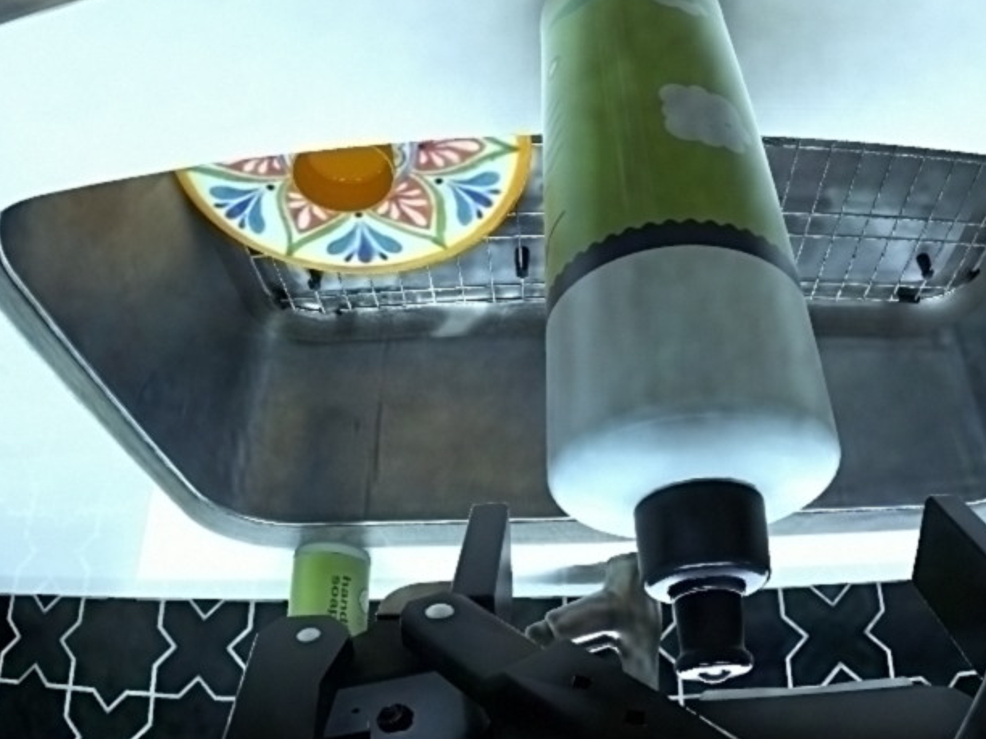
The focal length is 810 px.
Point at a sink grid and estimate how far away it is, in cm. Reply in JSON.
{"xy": [925, 272], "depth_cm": 67.6}
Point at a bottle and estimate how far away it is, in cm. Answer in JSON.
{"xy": [703, 255], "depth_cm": 15.5}
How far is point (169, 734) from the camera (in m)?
0.722
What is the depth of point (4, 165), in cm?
27.0
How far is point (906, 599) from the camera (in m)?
0.771
